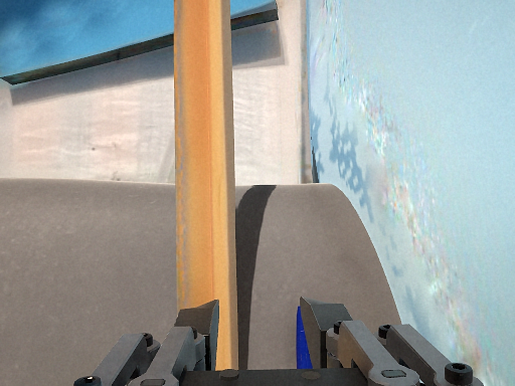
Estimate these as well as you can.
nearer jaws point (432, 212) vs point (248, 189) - point (432, 212)
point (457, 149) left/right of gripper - right
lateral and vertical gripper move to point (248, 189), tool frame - left by 0.2 cm, up by 2.8 cm
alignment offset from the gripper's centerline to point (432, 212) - right by 8.9 cm, up by 3.2 cm
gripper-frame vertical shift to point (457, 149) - up by 6.4 cm
